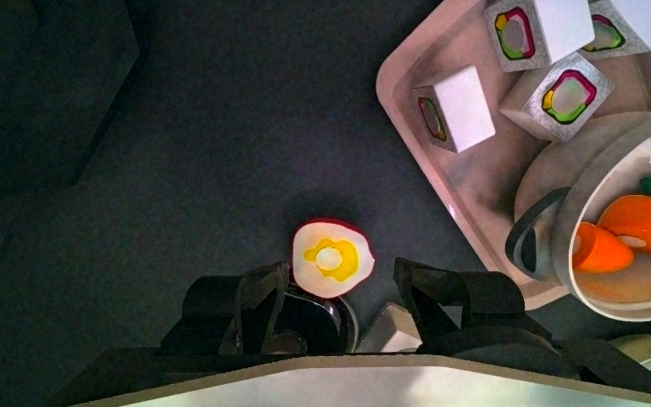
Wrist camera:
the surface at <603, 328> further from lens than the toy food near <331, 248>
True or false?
true
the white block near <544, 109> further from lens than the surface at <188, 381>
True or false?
true
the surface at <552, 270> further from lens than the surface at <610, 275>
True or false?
false
